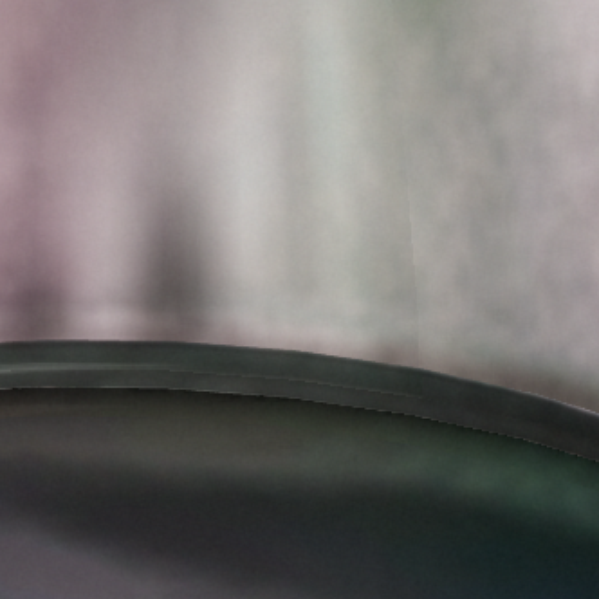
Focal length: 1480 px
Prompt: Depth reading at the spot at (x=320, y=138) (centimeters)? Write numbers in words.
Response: Five centimetres

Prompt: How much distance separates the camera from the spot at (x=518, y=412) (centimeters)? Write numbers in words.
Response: Four centimetres

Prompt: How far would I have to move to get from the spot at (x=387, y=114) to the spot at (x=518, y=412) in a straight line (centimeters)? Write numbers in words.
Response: One centimetre

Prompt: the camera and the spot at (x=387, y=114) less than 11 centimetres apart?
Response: Yes

